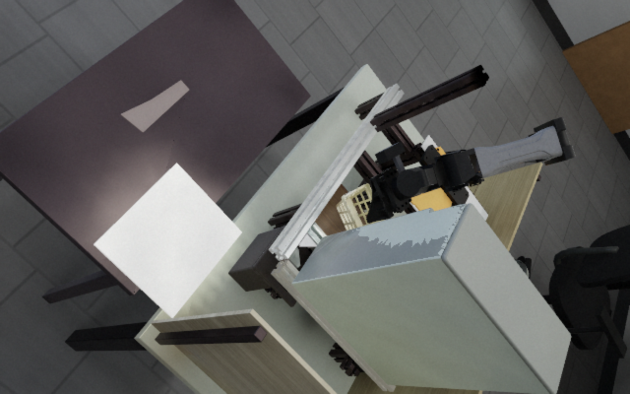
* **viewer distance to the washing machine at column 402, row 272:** 996 mm
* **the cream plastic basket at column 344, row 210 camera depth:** 1442 mm
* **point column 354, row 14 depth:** 2999 mm
